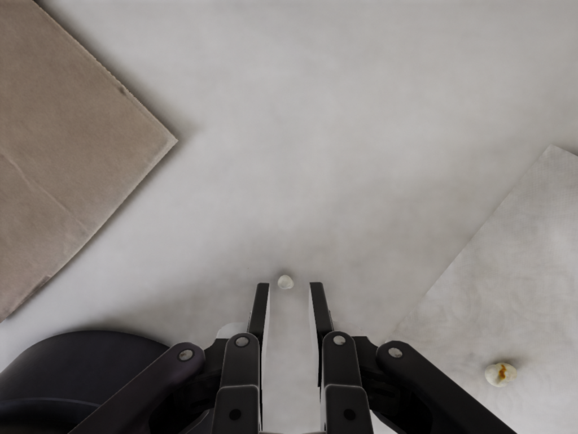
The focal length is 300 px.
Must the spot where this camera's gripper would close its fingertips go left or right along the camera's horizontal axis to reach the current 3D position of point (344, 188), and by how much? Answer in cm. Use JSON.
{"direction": "right", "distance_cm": 2.8}

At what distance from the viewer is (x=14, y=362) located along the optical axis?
174 mm

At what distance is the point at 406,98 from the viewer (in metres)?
0.138

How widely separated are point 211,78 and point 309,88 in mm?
44

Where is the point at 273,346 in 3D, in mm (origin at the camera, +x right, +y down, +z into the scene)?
(-10, 83, 192)

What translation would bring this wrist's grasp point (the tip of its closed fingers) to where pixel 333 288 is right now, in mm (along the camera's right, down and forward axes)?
(25, 0, 22)

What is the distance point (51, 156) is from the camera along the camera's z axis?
14.3cm

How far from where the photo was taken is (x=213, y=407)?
10.6 cm

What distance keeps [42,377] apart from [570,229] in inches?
11.20

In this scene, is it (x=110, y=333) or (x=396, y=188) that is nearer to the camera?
(x=396, y=188)

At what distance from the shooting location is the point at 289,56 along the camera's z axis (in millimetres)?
131

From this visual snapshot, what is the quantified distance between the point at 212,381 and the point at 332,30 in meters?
0.144

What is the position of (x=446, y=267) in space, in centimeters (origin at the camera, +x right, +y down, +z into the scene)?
(9.0, 2.9, 17.1)

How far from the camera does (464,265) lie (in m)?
0.169

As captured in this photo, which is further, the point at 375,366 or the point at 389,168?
the point at 389,168

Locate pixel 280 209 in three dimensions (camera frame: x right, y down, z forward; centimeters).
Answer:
(-0.4, -0.4, 15.7)

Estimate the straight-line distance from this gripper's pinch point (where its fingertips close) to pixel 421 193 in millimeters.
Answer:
86

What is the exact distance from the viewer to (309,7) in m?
0.124

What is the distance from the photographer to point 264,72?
5.24 inches

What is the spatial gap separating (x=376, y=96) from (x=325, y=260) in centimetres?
8.7

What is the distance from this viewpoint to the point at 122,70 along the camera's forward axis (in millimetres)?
132

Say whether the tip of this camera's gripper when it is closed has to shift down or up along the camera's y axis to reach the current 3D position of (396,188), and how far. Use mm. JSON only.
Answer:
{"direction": "up", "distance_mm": 56}

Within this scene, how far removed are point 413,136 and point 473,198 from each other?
0.158 feet

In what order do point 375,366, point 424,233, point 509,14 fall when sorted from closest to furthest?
point 375,366
point 509,14
point 424,233

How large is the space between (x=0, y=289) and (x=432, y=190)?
243 millimetres

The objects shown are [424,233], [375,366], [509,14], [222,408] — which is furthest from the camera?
[424,233]

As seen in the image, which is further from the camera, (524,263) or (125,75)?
(524,263)
